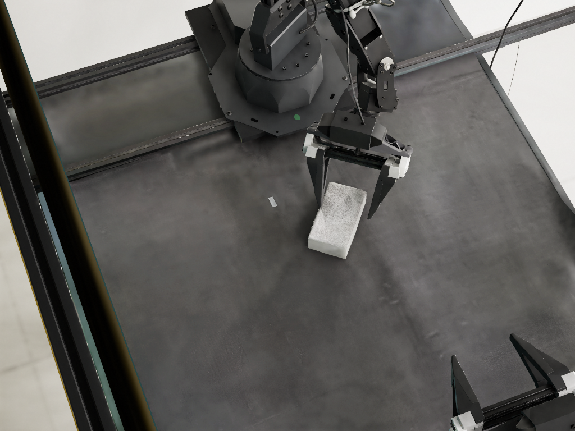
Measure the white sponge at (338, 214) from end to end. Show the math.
Actual size ≈ 10.7 cm
Opposite edges: (325, 253), (348, 186)
Size in pixels = √((348 − 325)² + (253 − 186)²) = 71 px
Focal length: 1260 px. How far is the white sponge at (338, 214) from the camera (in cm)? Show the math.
Depth = focal length × actual size ÷ size in pixels = 1260 × 10.7 ÷ 71 = 189.9 cm
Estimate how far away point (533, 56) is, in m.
2.953
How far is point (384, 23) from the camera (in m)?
2.053
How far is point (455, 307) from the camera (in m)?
1.772
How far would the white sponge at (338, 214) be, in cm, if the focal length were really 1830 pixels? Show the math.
Depth = focal length × actual size ÷ size in pixels = 1830 × 10.7 ÷ 71 = 275.8 cm
